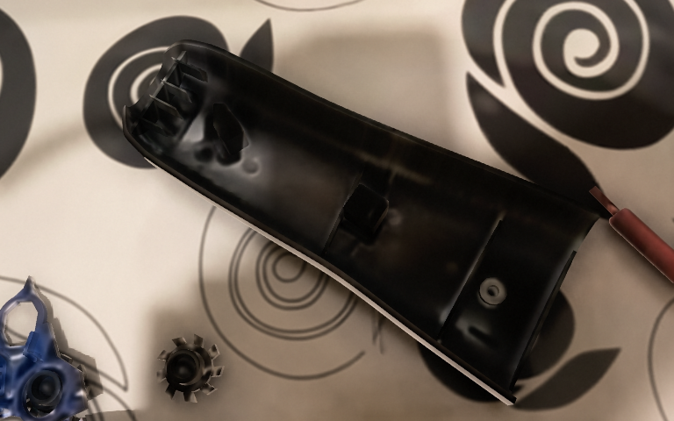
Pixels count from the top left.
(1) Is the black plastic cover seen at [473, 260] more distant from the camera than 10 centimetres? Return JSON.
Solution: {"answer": true}
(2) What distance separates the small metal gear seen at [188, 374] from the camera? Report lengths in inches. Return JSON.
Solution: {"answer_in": 7.2}
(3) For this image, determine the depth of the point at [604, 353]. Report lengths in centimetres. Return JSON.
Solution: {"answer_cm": 18.8}
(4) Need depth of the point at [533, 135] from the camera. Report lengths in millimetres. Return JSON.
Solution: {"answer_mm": 207}
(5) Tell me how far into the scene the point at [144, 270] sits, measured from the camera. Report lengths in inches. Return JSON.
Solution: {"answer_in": 7.8}
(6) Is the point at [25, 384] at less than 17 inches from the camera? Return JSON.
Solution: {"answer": true}
